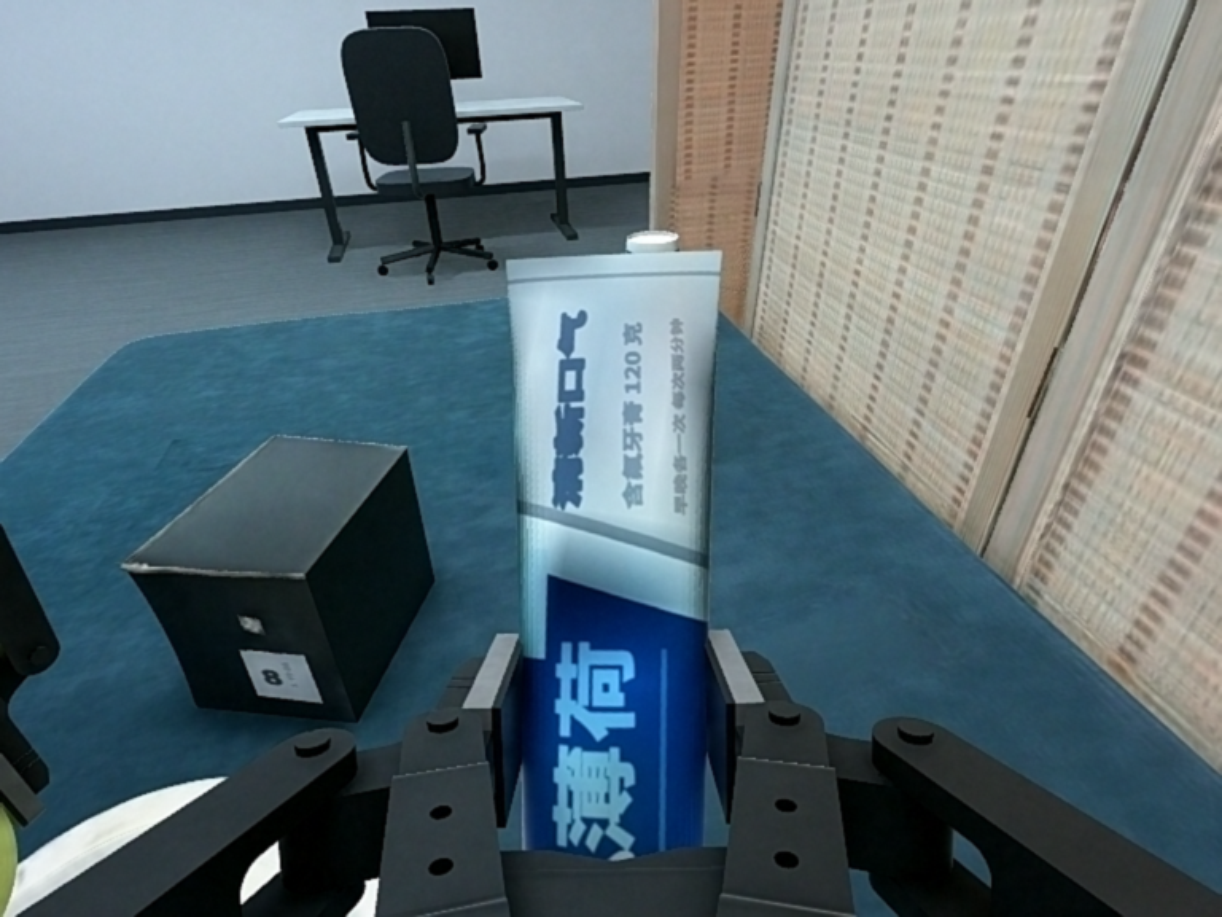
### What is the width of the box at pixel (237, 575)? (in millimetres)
Roughly 151 mm.

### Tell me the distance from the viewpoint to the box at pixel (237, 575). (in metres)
Roughly 0.286 m.

